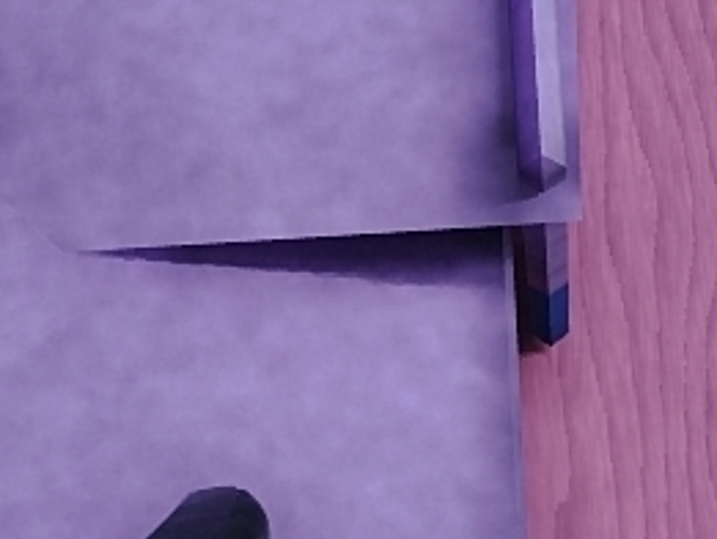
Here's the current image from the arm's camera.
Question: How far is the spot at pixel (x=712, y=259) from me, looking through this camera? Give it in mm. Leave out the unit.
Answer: 194

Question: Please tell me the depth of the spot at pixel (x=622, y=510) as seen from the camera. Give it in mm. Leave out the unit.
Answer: 177

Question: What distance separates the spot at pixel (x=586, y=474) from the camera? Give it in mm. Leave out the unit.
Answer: 178

